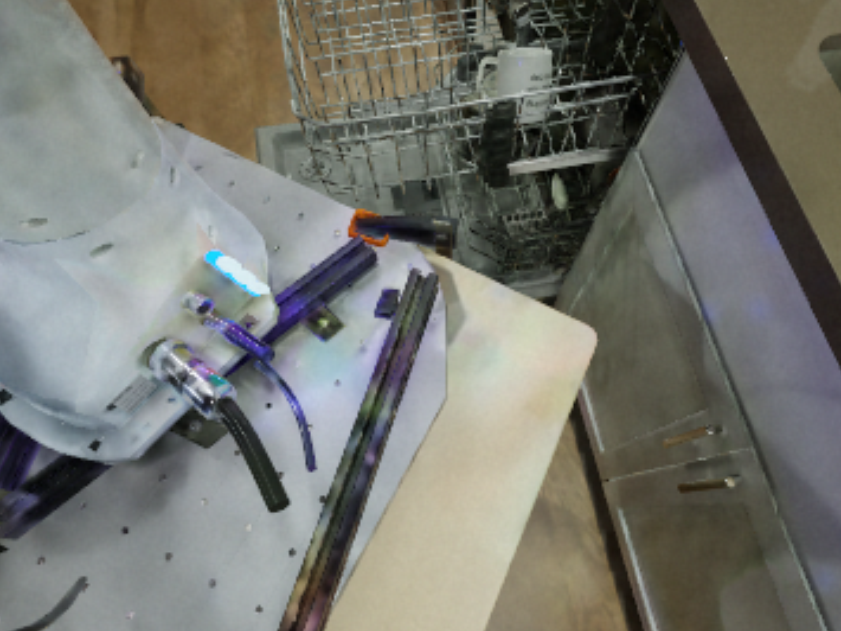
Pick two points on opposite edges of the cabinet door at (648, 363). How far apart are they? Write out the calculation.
Real size ≈ 41.9 cm
Edge pixels: (603, 204), (677, 464)
Size in pixels = √((677 − 603)² + (464 − 204)²) = 270 px
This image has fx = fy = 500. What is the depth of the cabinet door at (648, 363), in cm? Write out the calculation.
Depth = focal length × real size ÷ size in pixels = 500 × 41.9 ÷ 270 = 77.6 cm
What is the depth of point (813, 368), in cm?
45.2
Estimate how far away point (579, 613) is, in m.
1.106
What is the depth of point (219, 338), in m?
0.390
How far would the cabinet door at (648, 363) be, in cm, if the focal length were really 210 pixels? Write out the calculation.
Depth = focal length × real size ÷ size in pixels = 210 × 41.9 ÷ 270 = 32.6 cm
